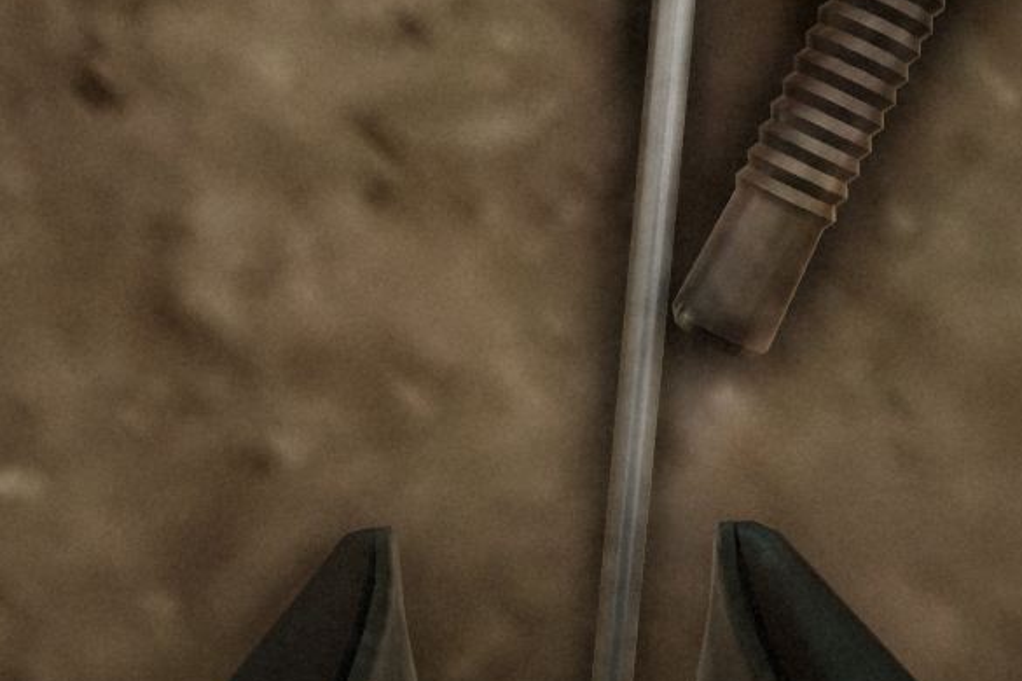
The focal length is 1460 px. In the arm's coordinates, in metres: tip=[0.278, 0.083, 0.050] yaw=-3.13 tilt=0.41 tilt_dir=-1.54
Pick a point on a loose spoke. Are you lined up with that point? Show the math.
Loose spoke: pixel (664, 61)
Going straight down, the gripper lands at: (546, 553)
Gap right in the image ≈ 0.008 m
Gap up in the image ≈ 0.037 m
Image right, in the arm's axes = (cos(yaw), sin(yaw)) = (cos(-3.13), sin(-3.13)) = (-1.000, -0.012)
Image up, in the arm's axes = (-sin(yaw), cos(yaw)) = (0.012, -1.000)
Move = gap right · image right + gap up · image up = 0.008 · (-1.000, -0.012) + 0.037 · (0.012, -1.000) = (-0.008, -0.037) m
New position = tip + move = (0.278, 0.083) + (-0.008, -0.037) = (0.270, 0.046) m
Length of the move = √((-0.008)² + (-0.037)²) = 0.038 m
Lined up (within 0.02 m)? 0.038 ≥ 0.02, so no
